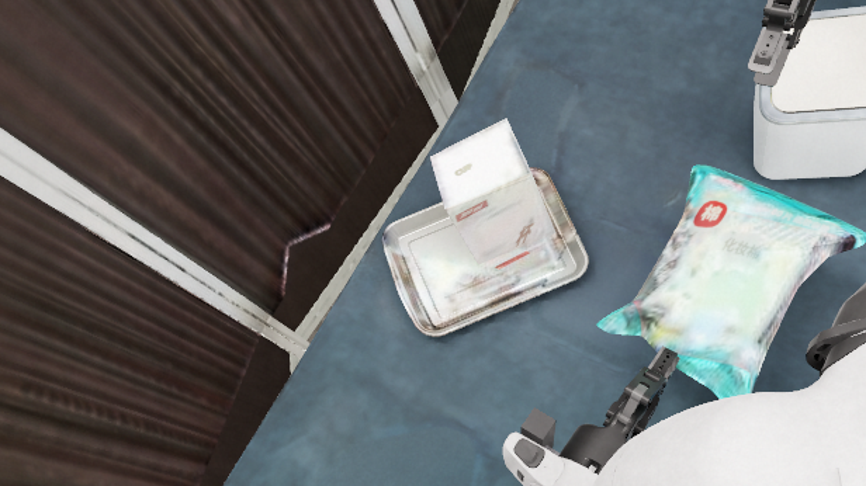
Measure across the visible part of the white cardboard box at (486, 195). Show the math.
True size ≈ 11.1 cm
Edge pixels: (448, 213), (532, 175)
Apparent size = sqrt((532 - 448)^2 + (213 - 175)^2) = 92 px
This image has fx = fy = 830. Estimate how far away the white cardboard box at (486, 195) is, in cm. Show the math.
Depth = focal length * true size / apparent size = 830 * 11.1 / 92 = 100.1 cm
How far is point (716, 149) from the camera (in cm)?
110.9
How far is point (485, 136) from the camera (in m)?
1.026
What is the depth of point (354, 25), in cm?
156.8
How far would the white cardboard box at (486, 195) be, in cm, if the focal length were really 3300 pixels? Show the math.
Depth = focal length * true size / apparent size = 3300 * 11.1 / 92 = 398.2 cm
